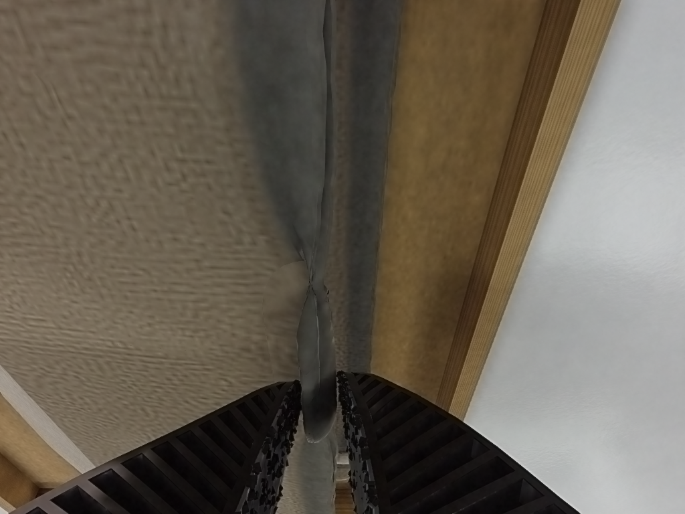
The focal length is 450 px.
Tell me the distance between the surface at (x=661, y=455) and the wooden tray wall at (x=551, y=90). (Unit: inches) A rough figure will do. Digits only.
11
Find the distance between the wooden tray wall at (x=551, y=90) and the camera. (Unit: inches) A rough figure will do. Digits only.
4
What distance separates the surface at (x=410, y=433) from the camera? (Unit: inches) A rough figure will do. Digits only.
3
